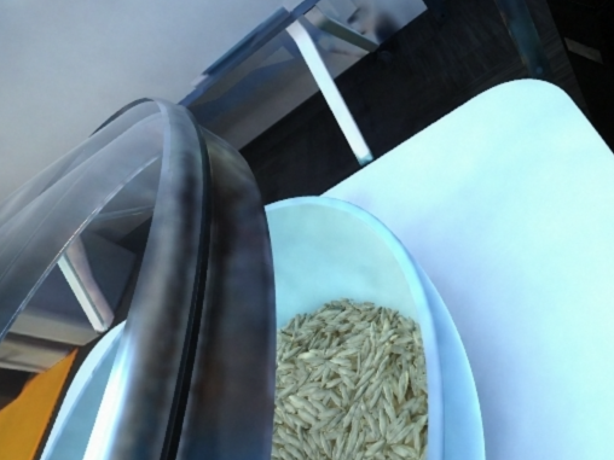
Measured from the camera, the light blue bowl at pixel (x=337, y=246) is 0.151 meters away.
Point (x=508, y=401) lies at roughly 0.130 meters from the camera.
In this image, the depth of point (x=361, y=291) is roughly 0.162 meters.
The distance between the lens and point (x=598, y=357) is 0.112 meters.
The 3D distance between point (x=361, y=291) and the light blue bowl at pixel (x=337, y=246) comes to 0.023 meters.
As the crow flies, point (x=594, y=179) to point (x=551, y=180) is 0.018 meters.
